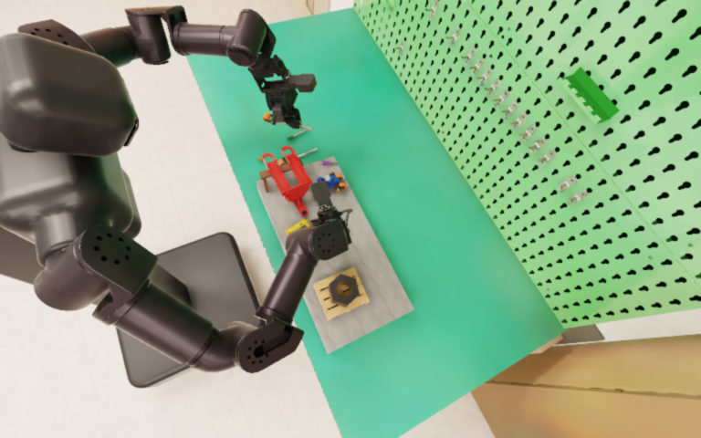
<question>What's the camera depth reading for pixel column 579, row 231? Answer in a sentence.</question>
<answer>I'd estimate 1064mm.</answer>
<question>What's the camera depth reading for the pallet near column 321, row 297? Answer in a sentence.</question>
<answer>I'd estimate 1062mm.</answer>
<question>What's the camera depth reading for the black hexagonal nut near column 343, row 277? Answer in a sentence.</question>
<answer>I'd estimate 1052mm.</answer>
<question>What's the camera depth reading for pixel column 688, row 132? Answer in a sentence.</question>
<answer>I'd estimate 741mm.</answer>
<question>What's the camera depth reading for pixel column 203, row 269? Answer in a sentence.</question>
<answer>I'd estimate 1698mm.</answer>
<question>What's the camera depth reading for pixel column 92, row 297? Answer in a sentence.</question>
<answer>I'd estimate 526mm.</answer>
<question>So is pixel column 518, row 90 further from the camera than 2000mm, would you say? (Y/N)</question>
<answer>N.</answer>
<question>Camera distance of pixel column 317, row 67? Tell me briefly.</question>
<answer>Maybe 1599mm.</answer>
